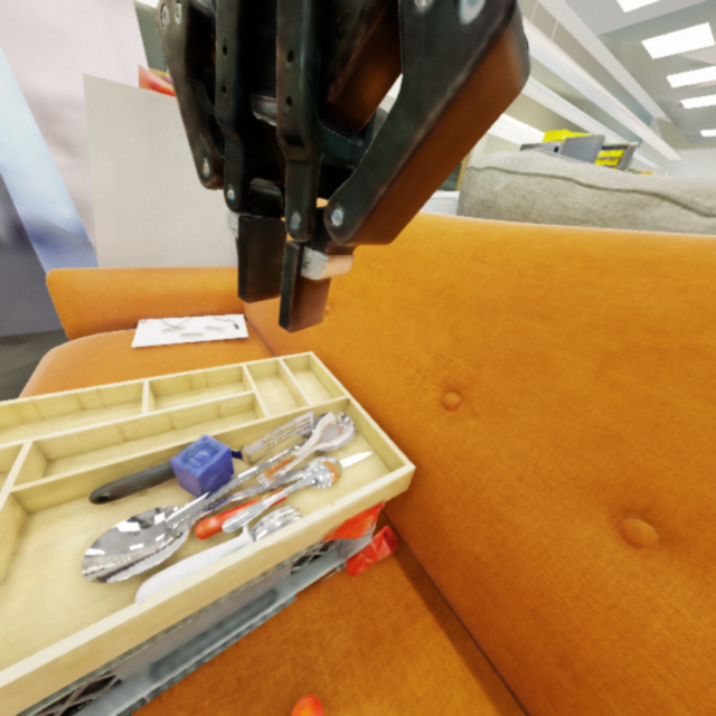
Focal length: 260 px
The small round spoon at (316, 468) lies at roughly 317 mm from the camera.
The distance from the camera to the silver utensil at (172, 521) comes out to 249 mm.
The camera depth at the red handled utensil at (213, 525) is 253 mm.
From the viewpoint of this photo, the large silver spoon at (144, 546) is 238 mm away.
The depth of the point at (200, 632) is 262 mm.
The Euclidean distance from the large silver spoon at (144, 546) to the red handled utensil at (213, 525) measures 57 mm.
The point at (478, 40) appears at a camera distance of 50 mm.
